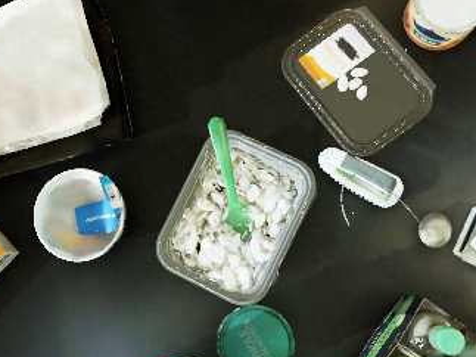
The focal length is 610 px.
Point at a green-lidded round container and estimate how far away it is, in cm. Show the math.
Position in the image: (251, 351)
Edge pixels: (218, 344), (294, 344)
Span in pixels = 294 − 218 = 76 px
Actual span ≈ 8.7 cm
Distance from the camera = focal length × actual span ÷ span in pixels = 610 × 8.7 ÷ 76 = 69.8 cm
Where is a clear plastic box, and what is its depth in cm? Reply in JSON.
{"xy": [268, 278], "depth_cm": 70.7}
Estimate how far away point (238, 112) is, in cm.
80.8
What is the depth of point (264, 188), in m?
0.76
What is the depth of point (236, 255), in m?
0.73
